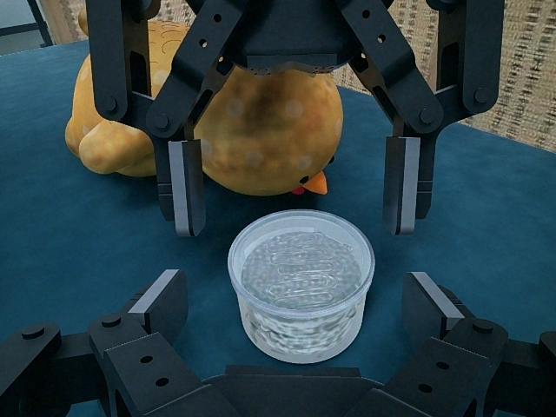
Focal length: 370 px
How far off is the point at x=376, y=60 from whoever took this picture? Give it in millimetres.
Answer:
120 millimetres
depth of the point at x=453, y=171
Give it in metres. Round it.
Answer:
0.26 metres
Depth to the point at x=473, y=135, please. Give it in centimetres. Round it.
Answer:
30 centimetres
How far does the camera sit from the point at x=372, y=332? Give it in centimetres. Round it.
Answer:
16 centimetres
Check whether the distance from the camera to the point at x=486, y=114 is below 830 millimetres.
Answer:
yes
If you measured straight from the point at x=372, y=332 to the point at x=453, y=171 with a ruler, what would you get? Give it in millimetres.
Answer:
152 millimetres
